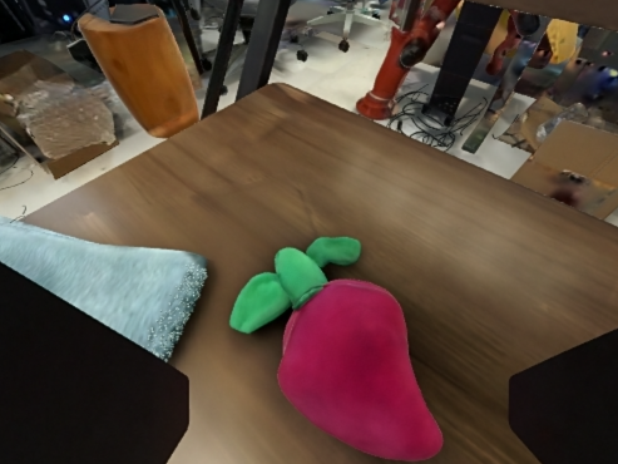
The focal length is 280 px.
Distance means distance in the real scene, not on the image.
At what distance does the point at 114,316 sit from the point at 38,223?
13.0cm

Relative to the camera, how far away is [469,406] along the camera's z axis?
13.2 cm

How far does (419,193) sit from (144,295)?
7.38 inches

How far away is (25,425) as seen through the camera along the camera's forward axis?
33 millimetres

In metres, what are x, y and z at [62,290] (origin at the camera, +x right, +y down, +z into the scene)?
(-0.121, 0.027, 0.148)

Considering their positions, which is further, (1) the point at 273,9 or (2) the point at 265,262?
(1) the point at 273,9

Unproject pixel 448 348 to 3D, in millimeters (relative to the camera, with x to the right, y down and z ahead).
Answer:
(75, 59, 147)

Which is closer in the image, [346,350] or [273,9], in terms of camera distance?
[346,350]

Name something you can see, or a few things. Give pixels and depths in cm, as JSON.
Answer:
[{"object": "plush toy", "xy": [334, 346], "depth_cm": 11.2}]

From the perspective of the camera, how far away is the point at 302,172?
0.225m

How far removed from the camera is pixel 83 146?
4.121 feet

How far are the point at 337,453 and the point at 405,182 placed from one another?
0.173 m

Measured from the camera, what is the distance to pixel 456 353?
14.5 centimetres

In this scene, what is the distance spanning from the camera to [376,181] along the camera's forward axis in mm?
216

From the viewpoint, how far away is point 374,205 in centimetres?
20.2

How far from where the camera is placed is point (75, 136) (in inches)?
49.28

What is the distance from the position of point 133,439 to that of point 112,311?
11.2 cm

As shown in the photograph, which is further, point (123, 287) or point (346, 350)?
point (123, 287)
